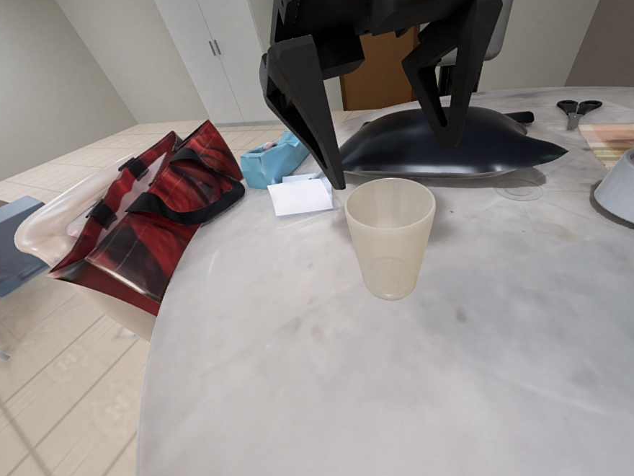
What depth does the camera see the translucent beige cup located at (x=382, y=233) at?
About 16.1 cm

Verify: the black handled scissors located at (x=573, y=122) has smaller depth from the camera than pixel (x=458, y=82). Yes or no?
No

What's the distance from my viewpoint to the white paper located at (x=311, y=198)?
About 34.6 cm

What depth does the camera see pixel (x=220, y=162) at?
About 50.5 cm

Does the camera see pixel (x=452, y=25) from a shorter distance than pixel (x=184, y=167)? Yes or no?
Yes

